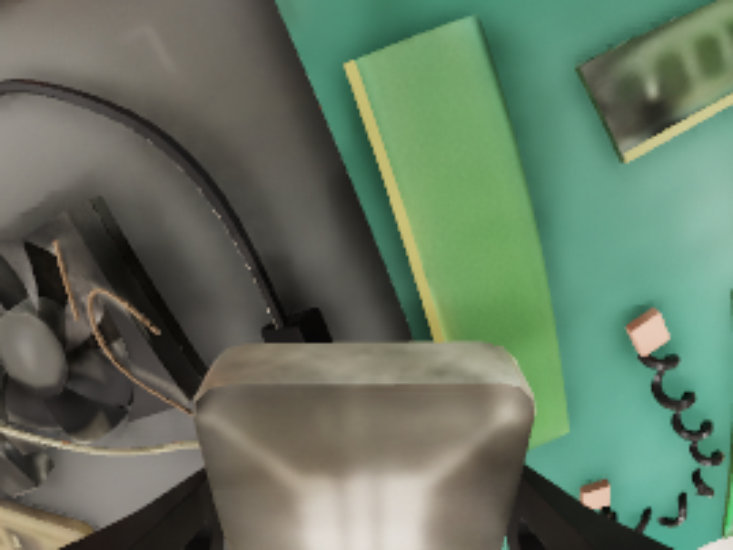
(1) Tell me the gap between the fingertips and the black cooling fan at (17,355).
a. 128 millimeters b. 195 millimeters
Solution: a.
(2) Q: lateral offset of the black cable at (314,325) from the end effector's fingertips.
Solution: 16 millimeters to the left
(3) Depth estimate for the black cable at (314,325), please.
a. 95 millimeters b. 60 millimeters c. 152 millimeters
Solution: c.
